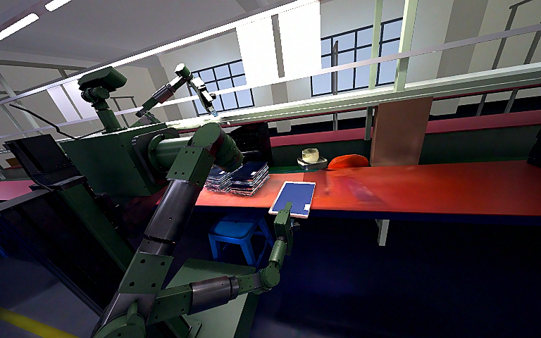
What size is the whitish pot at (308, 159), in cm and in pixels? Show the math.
Real span ≈ 18.3 cm
Edges: (298, 160), (323, 157)
Apparent span = √((323 - 298)² + (160 - 157)²) = 25 px
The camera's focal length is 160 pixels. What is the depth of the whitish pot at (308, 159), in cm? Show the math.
Distance from the camera = focal length × real span / apparent span = 160 × 18.3 / 25 = 117.1 cm
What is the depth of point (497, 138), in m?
1.118
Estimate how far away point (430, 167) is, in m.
0.905
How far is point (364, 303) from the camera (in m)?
0.949
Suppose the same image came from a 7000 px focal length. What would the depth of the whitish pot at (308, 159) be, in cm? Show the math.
Distance from the camera = focal length × real span / apparent span = 7000 × 18.3 / 25 = 5124.0 cm
